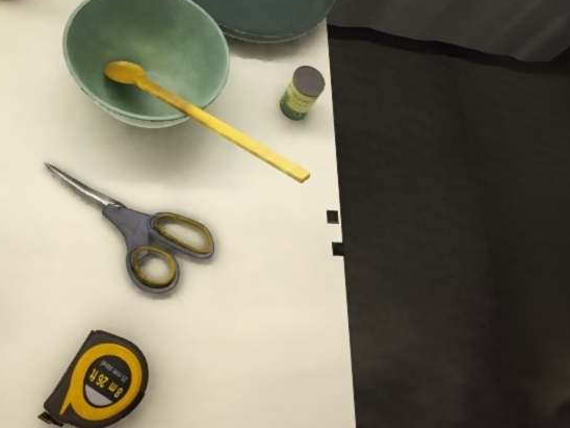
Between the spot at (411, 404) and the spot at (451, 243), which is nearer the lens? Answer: spot at (411, 404)
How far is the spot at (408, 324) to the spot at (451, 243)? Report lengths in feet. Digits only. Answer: 1.1
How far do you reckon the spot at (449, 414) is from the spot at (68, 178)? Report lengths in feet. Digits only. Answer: 4.2
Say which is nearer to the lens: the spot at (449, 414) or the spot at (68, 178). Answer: spot at (68, 178)
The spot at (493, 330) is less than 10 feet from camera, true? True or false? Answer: True.
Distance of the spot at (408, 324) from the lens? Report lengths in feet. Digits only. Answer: 4.7
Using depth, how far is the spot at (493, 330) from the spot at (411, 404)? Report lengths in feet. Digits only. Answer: 1.2
